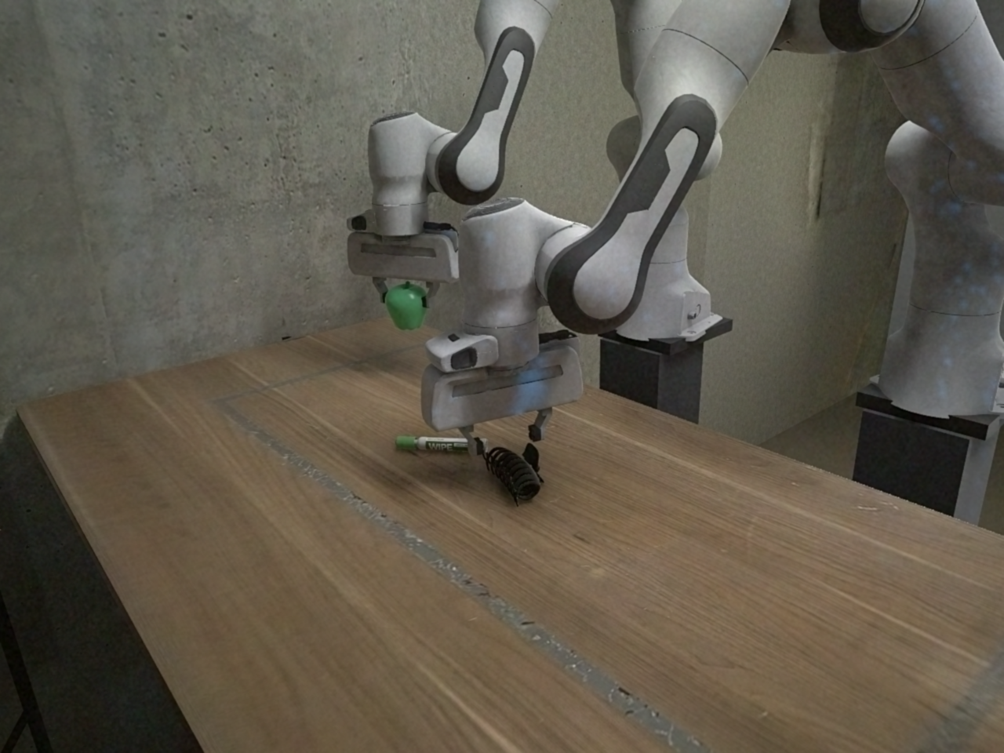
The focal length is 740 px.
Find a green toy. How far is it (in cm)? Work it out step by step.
Location: (401, 300)
Edges: (405, 284), (407, 329)
Size in the image = sqrt((407 - 405)^2 + (329 - 284)^2) = 45 px
True size: about 7.5 cm
Depth = focal length * true size / size in the image = 740 * 7.5 / 45 = 123.3 cm
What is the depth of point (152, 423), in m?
1.113
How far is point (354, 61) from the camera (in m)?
1.424
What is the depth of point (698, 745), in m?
0.535
